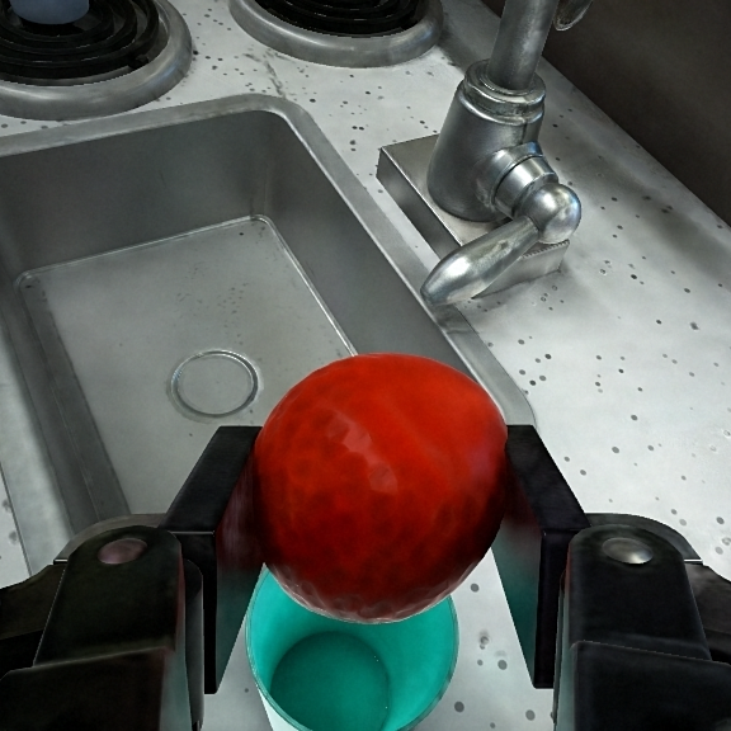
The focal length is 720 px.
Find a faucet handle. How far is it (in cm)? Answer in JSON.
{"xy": [528, 197], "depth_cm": 29.2}
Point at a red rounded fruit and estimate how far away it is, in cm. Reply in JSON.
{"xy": [401, 447], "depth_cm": 9.5}
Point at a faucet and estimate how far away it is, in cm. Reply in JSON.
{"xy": [514, 41], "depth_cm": 26.9}
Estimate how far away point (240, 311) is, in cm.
38.1
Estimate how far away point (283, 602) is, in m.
0.187
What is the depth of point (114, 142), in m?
0.352
